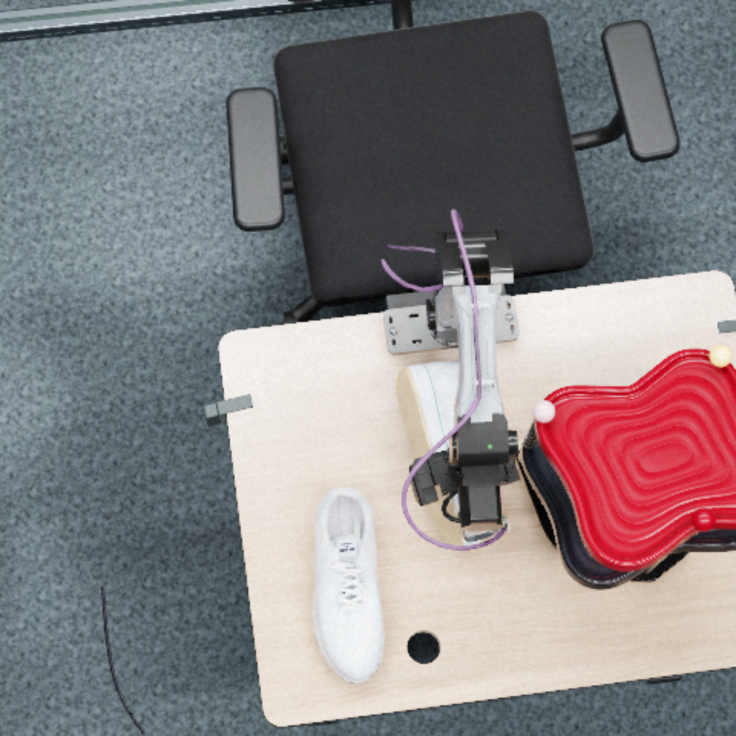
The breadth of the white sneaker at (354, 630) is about 0.09 meters.
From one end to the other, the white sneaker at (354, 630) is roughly 0.28 meters.
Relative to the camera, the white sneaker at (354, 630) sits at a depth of 2.78 meters.
